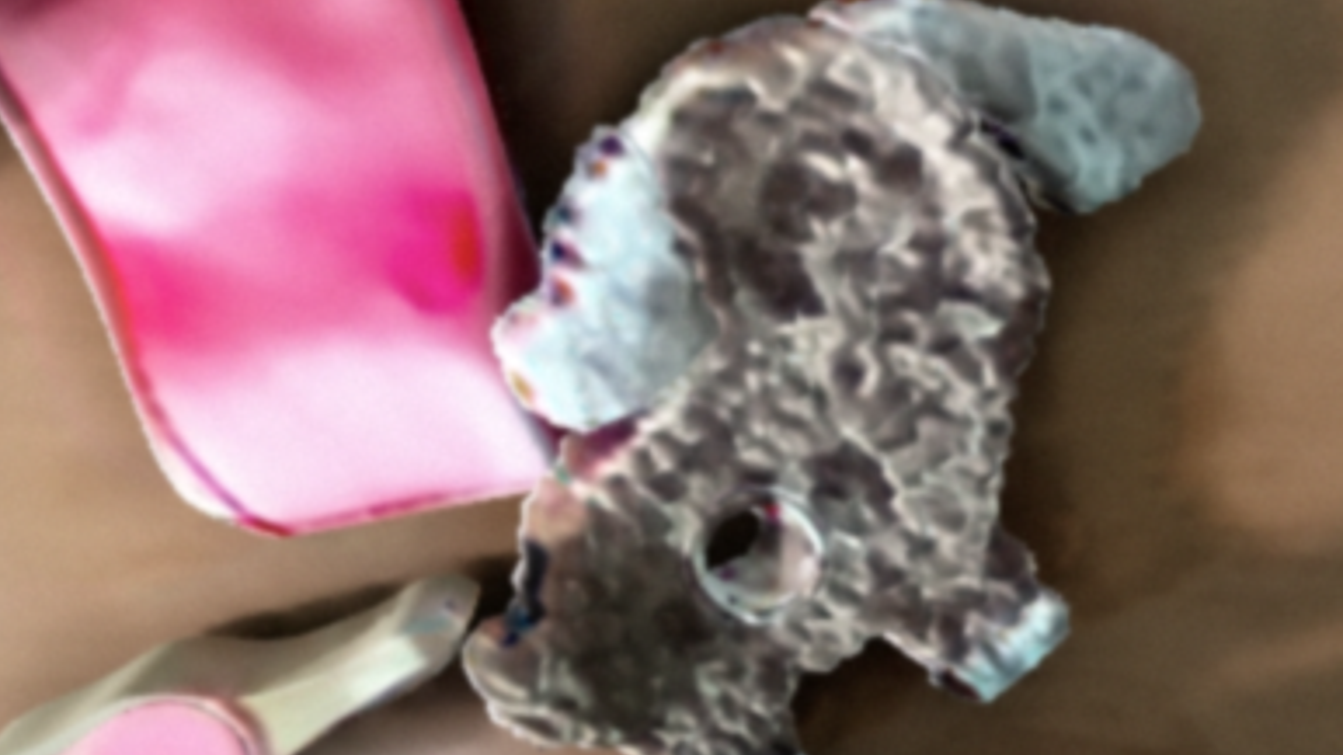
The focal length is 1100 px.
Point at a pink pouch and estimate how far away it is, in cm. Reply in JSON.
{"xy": [314, 120], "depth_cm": 8.1}
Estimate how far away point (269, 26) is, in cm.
7.8
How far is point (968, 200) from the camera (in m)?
0.085
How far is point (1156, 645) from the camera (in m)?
0.110
